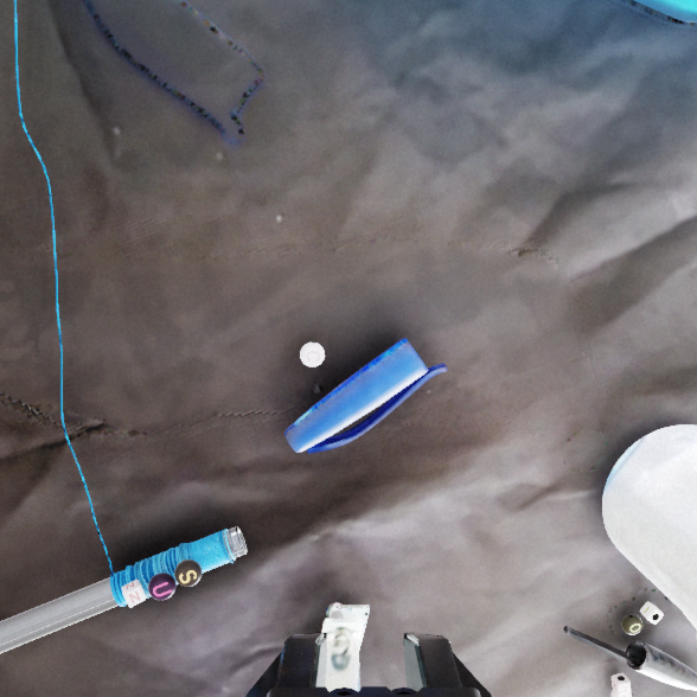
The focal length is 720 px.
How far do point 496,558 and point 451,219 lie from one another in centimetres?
10.8

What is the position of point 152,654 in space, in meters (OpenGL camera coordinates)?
(-0.058, -0.091, -0.214)

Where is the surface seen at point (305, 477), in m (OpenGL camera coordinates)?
(-0.013, -0.037, -0.209)

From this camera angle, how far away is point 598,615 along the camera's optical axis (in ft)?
0.792

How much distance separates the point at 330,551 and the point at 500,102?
0.449ft

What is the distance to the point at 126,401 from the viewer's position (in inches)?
7.61

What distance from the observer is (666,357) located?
0.725 feet

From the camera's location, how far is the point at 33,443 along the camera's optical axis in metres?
0.191

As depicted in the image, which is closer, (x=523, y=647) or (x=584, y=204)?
(x=584, y=204)

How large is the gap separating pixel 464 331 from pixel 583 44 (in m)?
0.083

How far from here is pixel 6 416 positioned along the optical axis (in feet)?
0.618

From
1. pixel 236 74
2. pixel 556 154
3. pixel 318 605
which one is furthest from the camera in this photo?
pixel 318 605

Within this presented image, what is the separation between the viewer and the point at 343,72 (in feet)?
0.598

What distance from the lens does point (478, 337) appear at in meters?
0.207

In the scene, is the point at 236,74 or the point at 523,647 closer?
the point at 236,74

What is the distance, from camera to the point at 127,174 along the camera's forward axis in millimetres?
178

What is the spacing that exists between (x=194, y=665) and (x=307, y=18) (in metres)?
0.185

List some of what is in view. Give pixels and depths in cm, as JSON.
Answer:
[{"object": "blue pen cap", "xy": [331, 415], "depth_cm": 19.3}]
